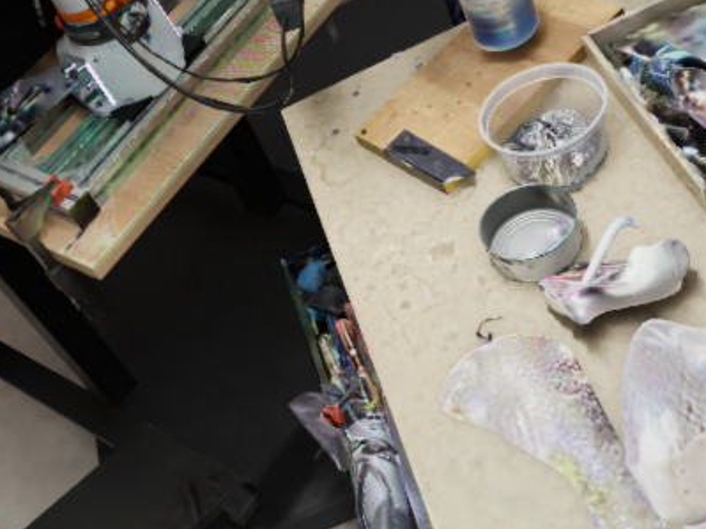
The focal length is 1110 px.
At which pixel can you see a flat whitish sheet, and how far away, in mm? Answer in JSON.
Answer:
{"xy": [544, 398], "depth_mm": 890}

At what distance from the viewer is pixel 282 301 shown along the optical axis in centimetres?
233.8

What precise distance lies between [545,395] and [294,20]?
1.338 feet

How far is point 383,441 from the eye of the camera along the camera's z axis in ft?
3.507

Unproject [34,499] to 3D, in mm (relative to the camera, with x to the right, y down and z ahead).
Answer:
(-656, 485, 2233)

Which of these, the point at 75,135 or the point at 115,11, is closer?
the point at 115,11

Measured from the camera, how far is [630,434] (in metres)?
0.830

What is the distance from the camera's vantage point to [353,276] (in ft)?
3.466

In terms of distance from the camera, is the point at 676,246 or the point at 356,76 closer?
the point at 676,246

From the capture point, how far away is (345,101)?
122.3 centimetres

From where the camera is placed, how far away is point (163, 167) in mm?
1538

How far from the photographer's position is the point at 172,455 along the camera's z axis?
2.047m

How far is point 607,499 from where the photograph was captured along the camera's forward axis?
0.822 m

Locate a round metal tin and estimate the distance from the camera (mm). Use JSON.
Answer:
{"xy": [551, 241], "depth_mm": 996}

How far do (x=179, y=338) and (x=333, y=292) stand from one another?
1153mm

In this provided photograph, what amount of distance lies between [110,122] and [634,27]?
2.609ft

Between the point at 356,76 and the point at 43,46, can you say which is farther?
the point at 43,46

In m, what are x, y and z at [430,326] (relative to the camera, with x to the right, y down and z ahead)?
(0.069, 0.055, 0.987)

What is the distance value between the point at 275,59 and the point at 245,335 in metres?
0.835
